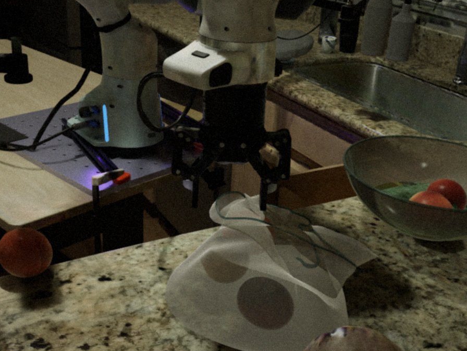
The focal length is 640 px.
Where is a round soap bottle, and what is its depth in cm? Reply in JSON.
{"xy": [402, 31], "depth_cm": 206.6}
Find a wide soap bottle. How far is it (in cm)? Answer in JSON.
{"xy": [379, 16], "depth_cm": 209.5}
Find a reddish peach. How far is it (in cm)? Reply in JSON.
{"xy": [20, 246], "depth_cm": 78.6}
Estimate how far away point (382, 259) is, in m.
0.93
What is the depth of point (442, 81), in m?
1.94
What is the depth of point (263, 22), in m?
0.69
